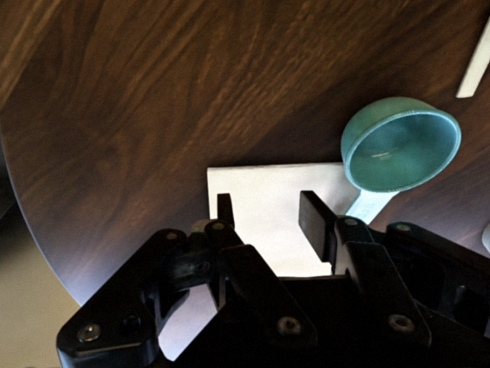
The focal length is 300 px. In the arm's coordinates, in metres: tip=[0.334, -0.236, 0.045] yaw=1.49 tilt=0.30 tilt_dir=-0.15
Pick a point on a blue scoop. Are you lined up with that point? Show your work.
Blue scoop: at (412, 130)
Where the gripper would land: (252, 157)
Offset right in the picture ≈ 0.102 m
Offset up in the picture ≈ 0.022 m
Picture right, in the arm's axes = (cos(yaw), sin(yaw)) = (cos(1.49), sin(1.49)) = (0.081, 0.997)
Picture up, in the arm's axes = (-sin(yaw), cos(yaw)) = (-0.997, 0.081)
Move = offset right × picture right + offset up × picture up = 0.102 × (0.081, 0.997) + 0.022 × (-0.997, 0.081) = (-0.014, 0.103) m
New position = tip + move = (0.334, -0.236) + (-0.014, 0.103) = (0.320, -0.133) m
Length of the move = √((-0.014)² + 0.103²) = 0.104 m
Lined up (within 0.02 m)? 0.104 ≥ 0.02, so no
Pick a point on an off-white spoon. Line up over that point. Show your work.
Off-white spoon: at (471, 80)
Where the gripper would land: (252, 157)
Offset right in the picture ≈ 0.128 m
Offset up in the picture ≈ 0.055 m
Picture right, in the arm's axes = (cos(yaw), sin(yaw)) = (cos(1.49), sin(1.49)) = (0.081, 0.997)
Picture up, in the arm's axes = (-sin(yaw), cos(yaw)) = (-0.997, 0.081)
Move = offset right × picture right + offset up × picture up = 0.128 × (0.081, 0.997) + 0.055 × (-0.997, 0.081) = (-0.044, 0.132) m
New position = tip + move = (0.334, -0.236) + (-0.044, 0.132) = (0.290, -0.104) m
Length of the move = √((-0.044)² + 0.132²) = 0.139 m
Lined up before moving (within 0.02 m)? 0.139 ≥ 0.02, so no
